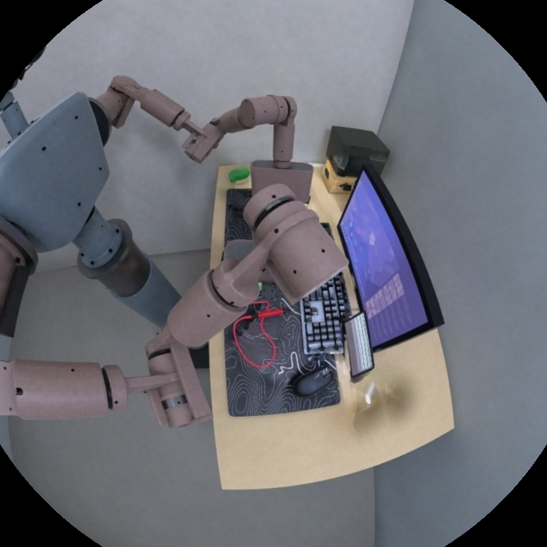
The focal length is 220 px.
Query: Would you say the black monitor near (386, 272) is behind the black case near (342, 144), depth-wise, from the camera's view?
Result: No.
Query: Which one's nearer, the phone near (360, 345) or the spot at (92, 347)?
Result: The phone near (360, 345).
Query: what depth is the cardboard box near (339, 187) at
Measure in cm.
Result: 87.3 cm.
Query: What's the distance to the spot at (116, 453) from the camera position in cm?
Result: 85.6 cm.
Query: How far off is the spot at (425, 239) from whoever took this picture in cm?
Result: 66.2 cm.
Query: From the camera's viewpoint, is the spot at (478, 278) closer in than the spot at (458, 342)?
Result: Yes.
